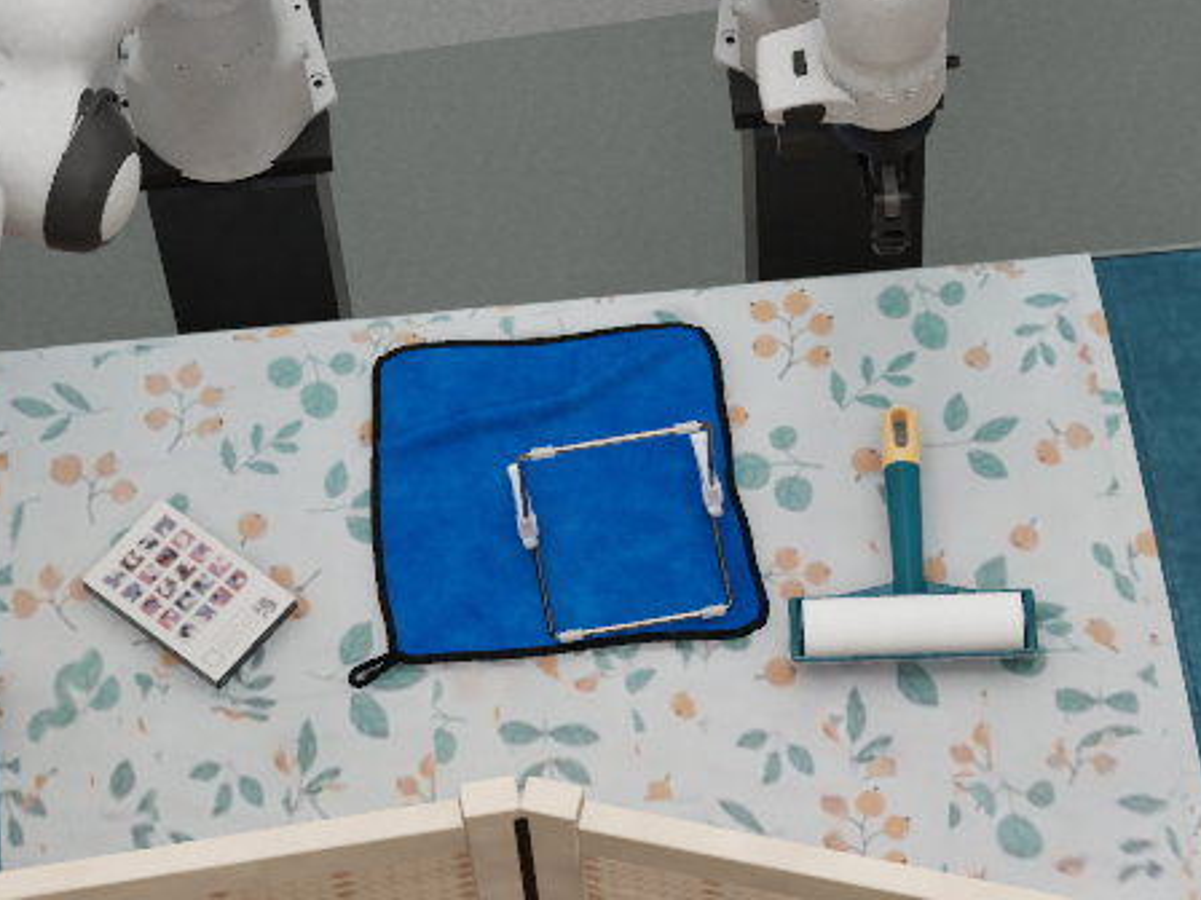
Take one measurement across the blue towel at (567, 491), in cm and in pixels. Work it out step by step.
Physical span ~ 28.7 cm
Edge pixels: (370, 517), (734, 470)
Apparent span = sqrt((734 - 370)**2 + (517 - 470)**2) = 367 px
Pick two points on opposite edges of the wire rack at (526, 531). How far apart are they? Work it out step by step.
Physical span ~ 15.1 cm
Edge pixels: (529, 549), (720, 516)
Apparent span = sqrt((720 - 529)**2 + (549 - 516)**2) = 194 px
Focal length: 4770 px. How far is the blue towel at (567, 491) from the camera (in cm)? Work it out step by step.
Depth = focal length * physical span / apparent span = 4770 * 28.7 / 367 = 373.0 cm
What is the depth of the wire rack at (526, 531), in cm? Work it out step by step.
Depth = focal length * physical span / apparent span = 4770 * 15.1 / 194 = 371.3 cm
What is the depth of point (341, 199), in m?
4.757
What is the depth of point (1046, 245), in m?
4.647
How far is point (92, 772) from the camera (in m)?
3.658
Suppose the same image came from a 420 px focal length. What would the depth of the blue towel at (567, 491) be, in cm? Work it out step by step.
Depth = focal length * physical span / apparent span = 420 * 28.7 / 367 = 32.8 cm
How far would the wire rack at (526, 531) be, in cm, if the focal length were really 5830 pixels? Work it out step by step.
Depth = focal length * physical span / apparent span = 5830 * 15.1 / 194 = 453.8 cm
